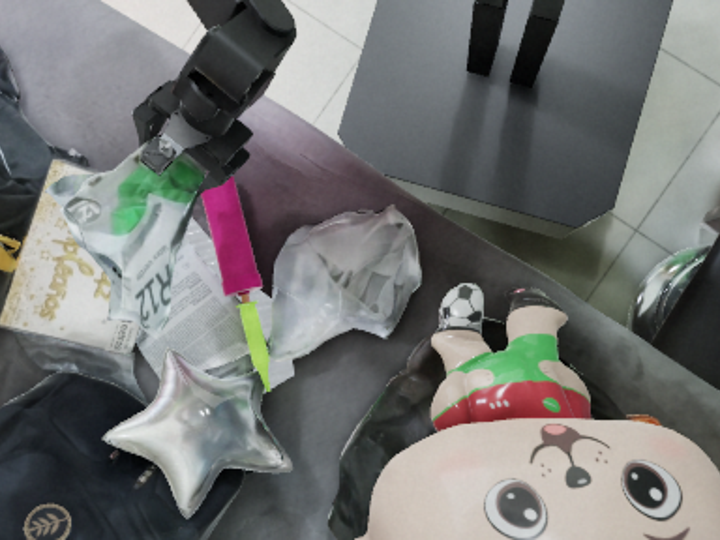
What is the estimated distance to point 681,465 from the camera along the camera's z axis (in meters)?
0.665

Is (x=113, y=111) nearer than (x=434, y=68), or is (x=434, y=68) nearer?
(x=113, y=111)

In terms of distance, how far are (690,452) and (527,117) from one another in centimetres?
101.7

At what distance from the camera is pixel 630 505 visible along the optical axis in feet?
2.034

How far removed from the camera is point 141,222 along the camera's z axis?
2.742ft

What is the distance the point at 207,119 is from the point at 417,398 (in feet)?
1.406

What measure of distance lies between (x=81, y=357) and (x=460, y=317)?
1.667 feet

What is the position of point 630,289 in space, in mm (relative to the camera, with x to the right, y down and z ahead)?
(644, 47, 1772)

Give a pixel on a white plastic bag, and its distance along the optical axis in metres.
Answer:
[347,257], 0.948 metres

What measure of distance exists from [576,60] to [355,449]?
1.029 meters

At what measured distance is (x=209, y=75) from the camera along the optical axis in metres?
0.745

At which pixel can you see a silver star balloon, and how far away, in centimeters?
[218,435], 88.6 centimeters

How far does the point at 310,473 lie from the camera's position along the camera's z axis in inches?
38.57

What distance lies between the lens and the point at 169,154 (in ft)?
2.413

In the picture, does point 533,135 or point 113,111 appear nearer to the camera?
point 113,111

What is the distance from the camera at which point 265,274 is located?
0.995m

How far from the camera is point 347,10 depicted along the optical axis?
189.2 cm

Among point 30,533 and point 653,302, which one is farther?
point 653,302

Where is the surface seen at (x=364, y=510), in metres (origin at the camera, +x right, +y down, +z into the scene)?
(0.006, 0.298, 0.921)
